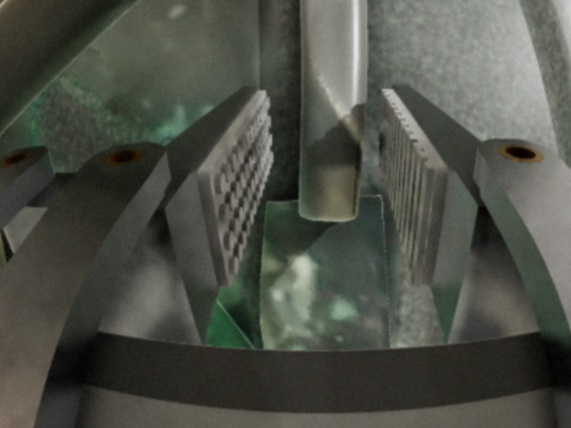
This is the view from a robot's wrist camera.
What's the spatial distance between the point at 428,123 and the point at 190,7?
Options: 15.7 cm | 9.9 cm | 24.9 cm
9.9 cm
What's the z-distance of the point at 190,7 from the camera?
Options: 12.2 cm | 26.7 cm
12.2 cm
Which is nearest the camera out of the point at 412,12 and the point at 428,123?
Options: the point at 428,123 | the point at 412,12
the point at 428,123
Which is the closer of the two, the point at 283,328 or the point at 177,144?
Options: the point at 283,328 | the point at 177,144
the point at 177,144
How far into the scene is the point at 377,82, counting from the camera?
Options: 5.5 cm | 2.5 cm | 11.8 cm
11.8 cm
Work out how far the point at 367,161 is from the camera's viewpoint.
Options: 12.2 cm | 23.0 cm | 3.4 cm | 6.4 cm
12.2 cm
